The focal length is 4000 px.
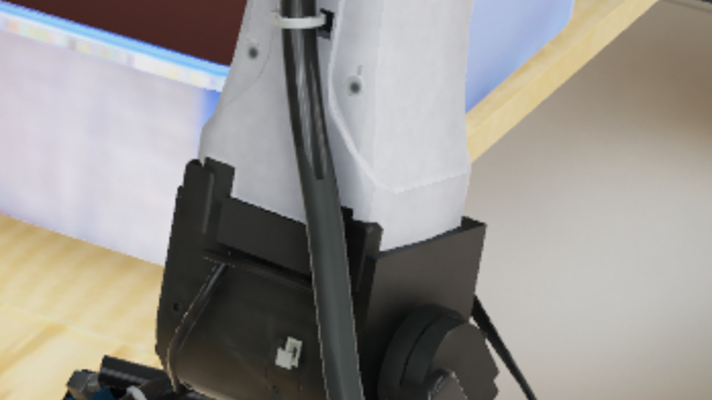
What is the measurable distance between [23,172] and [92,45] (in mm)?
91

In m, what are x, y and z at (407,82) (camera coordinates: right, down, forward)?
(0.014, -0.031, 1.060)

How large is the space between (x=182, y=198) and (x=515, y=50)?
0.698 m

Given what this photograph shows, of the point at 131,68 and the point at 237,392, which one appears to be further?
the point at 131,68

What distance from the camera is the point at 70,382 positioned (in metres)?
1.237

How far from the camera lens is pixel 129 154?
63.06 inches

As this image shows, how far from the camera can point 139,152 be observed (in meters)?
1.598

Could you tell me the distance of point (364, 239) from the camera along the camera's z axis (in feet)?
3.465

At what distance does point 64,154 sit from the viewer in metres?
1.620

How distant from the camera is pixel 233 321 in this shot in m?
1.084

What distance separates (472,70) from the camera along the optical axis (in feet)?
5.684

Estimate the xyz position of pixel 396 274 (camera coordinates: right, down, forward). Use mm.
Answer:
(11, 20, 1067)

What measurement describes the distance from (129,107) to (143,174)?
1.22 inches

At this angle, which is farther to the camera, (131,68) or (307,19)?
(131,68)

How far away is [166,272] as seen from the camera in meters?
1.094

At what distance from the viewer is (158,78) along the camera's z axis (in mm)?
1573

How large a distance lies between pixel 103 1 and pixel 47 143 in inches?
2.70

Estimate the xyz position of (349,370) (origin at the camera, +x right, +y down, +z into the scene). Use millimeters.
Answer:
(-2, 44, 1040)

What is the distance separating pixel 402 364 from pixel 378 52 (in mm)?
86

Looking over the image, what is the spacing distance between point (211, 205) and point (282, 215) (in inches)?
0.92
